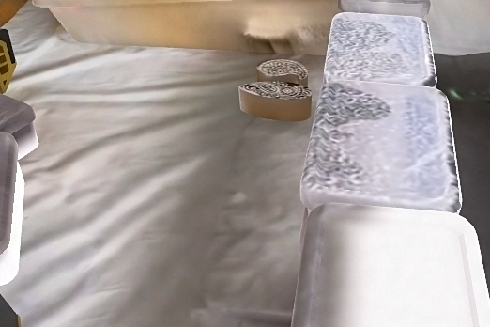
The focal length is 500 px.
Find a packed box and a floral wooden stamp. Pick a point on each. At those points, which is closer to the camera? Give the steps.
Packed box: at (395, 276), depth ≈ 24.3 cm
Floral wooden stamp: at (274, 92), depth ≈ 56.6 cm
Comparison: 24.3 < 56.6
Answer: packed box
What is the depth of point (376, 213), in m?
0.27
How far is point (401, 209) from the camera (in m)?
0.27
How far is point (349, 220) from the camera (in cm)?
27.0
